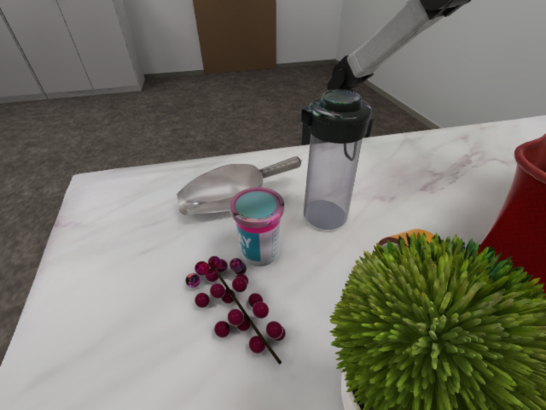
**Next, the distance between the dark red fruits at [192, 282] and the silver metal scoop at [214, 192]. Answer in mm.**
199

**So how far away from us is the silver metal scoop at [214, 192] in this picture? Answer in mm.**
533

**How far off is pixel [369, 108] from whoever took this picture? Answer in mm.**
360

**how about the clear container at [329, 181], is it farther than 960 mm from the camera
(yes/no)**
No.

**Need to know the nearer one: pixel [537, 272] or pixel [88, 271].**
pixel [537, 272]

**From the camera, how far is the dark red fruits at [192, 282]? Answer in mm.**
378

